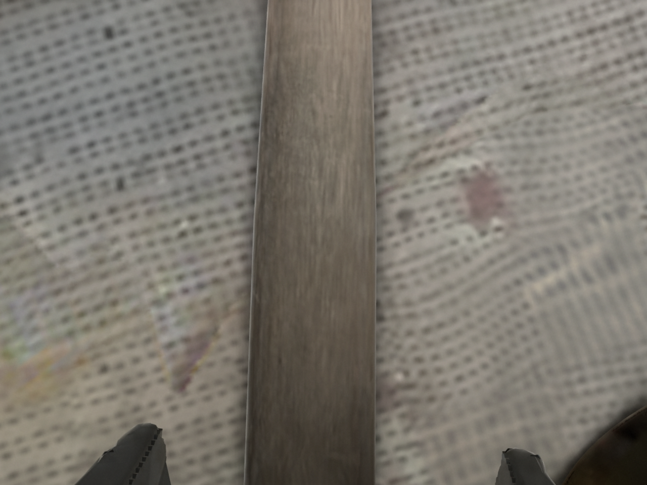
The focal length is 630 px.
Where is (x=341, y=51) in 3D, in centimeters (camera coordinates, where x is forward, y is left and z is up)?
(16.5, -0.5, 5.0)

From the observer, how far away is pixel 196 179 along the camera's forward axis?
0.596 ft

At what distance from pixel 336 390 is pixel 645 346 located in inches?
4.05

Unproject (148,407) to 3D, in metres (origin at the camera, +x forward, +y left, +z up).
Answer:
(0.173, 0.048, -0.045)

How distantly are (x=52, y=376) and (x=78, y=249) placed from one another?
3.5cm

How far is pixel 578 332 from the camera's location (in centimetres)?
19.1

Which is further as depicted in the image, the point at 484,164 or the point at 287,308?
the point at 484,164

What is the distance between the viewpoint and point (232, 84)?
0.186 m

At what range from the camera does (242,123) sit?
18.5 cm

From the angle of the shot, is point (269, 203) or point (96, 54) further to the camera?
point (96, 54)

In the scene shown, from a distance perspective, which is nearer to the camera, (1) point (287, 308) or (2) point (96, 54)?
(1) point (287, 308)

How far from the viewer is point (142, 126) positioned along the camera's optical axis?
0.596ft

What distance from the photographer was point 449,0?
0.199 m

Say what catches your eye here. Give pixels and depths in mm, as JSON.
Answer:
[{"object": "long flat wooden plank", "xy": [315, 220], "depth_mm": 159}]

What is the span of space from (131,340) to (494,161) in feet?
0.392

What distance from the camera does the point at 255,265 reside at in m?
0.159

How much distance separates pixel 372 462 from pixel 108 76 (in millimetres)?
129

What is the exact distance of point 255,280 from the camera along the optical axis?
0.520 feet
